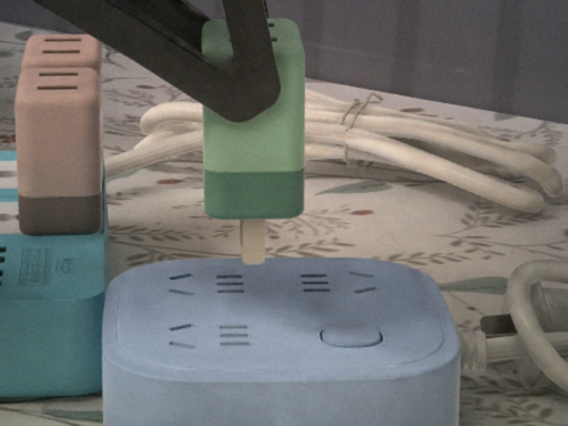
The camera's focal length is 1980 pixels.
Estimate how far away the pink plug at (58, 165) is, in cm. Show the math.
Physical size: about 5.7 cm
Opposite edges: (56, 67), (60, 236)
Size in pixels = sqrt((60 - 56)^2 + (236 - 67)^2) = 169 px
Distance = focal length * physical size / size in pixels = 1980 * 5.7 / 169 = 66.8 cm
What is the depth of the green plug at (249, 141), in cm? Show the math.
Physical size: about 2.6 cm
Opposite edges: (203, 141), (305, 141)
Size in pixels = 305 - 203 = 102 px
Distance = focal length * physical size / size in pixels = 1980 * 2.6 / 102 = 50.5 cm
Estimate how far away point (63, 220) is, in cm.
62.0
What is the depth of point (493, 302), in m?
0.659
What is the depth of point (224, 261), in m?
0.601
